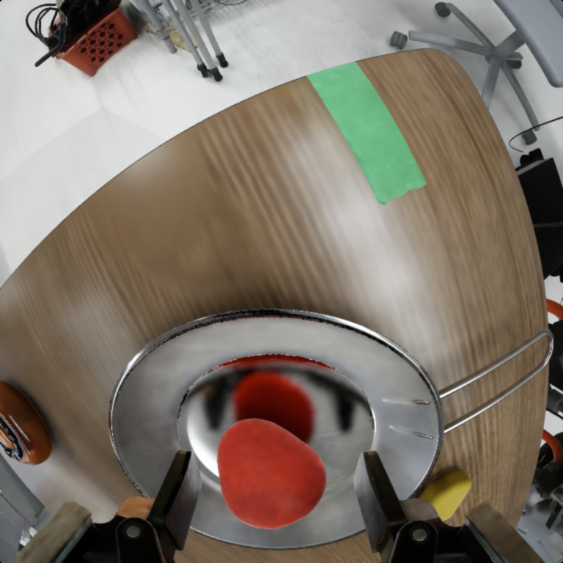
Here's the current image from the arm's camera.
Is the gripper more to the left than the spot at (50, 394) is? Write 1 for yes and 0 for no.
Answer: 0
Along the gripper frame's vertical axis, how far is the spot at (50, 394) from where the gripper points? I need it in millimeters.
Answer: 7 up
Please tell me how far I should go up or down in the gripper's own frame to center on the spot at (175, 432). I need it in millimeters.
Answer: 4 up
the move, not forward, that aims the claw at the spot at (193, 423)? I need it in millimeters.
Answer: 38 to the left, 9 up
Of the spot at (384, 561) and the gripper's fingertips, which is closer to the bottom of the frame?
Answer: the spot at (384, 561)
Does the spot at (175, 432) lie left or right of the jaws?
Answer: left
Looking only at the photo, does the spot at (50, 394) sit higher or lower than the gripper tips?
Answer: higher
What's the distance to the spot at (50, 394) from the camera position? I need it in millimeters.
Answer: 109
